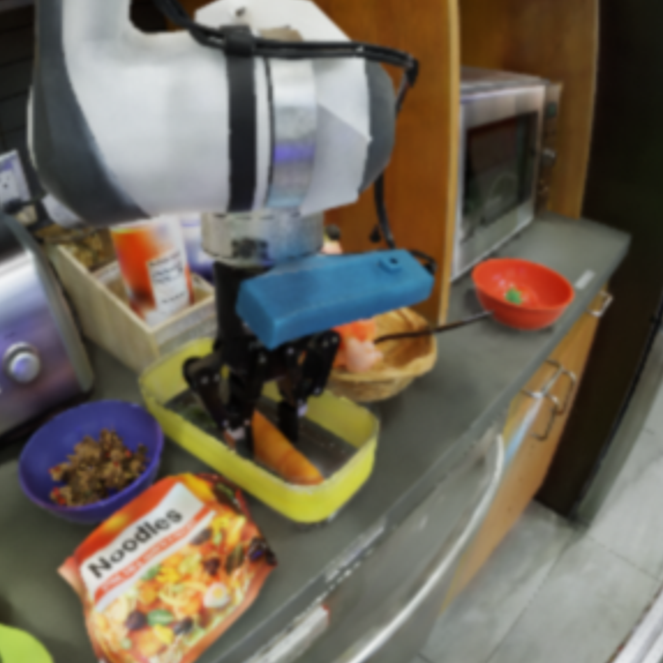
From the look of it, the blue bowl @ [118, 414] is 48.9 cm from the camera.
From the look of it, the surface at [202, 294] is 60.6 cm from the camera.
The surface at [352, 326] appears at a camera distance of 53.0 cm.
